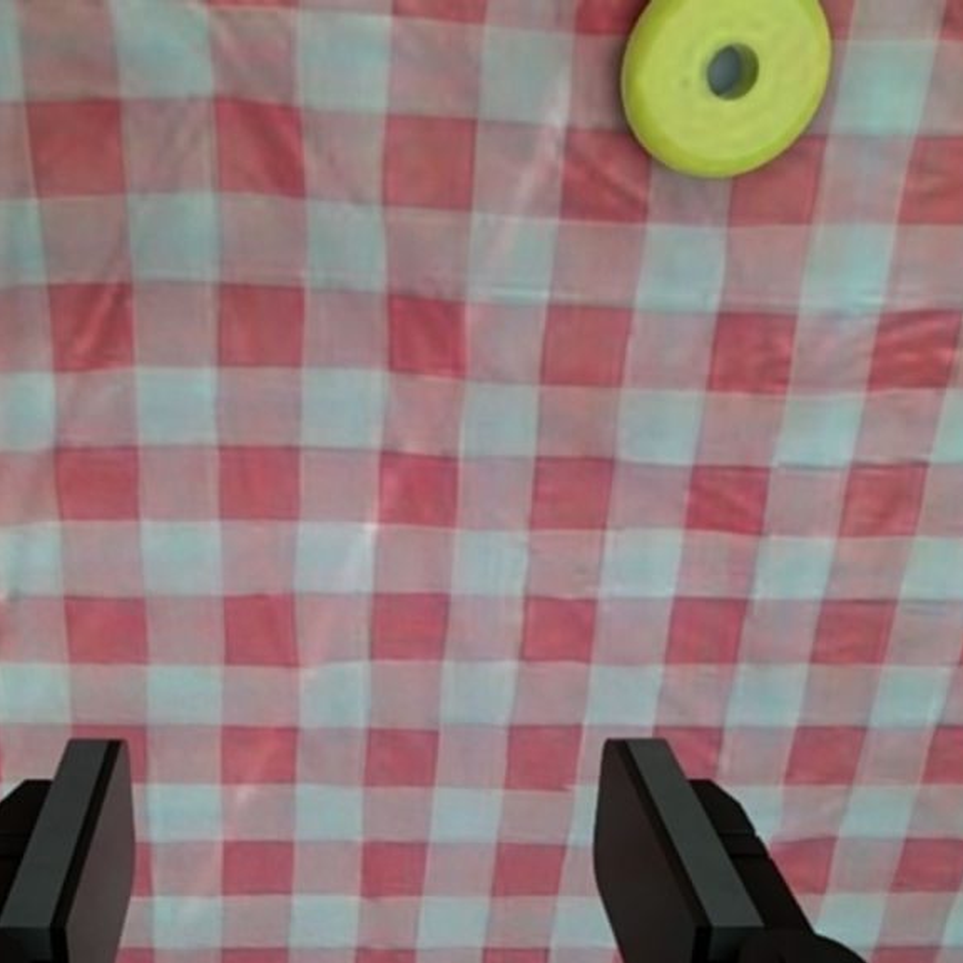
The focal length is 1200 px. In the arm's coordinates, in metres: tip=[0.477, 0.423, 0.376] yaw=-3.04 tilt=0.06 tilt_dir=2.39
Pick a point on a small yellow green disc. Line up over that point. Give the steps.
Small yellow green disc: pixel (664, 52)
Spot straight below the gripper: (301, 278)
Error right in the picture: about 0.115 m
Error up in the picture: about 0.075 m
Picture right, in the arm's axes = (cos(yaw), sin(yaw)) = (cos(-3.04), sin(-3.04)) = (-0.995, -0.101)
Picture up, in the arm's axes = (-sin(yaw), cos(yaw)) = (0.101, -0.995)
Move = error right * picture right + error up * picture up = 0.115 * (-0.995, -0.101) + 0.075 * (0.101, -0.995) = (-0.107, -0.086) m
Goal = tip + move = (0.477, 0.423) + (-0.107, -0.086) = (0.370, 0.337) m
Distance to move = sqrt((-0.107)^2 + (-0.086)^2) = 0.137 m
Already lined up (within 0.02 m)? 0.137 >= 0.02, so no
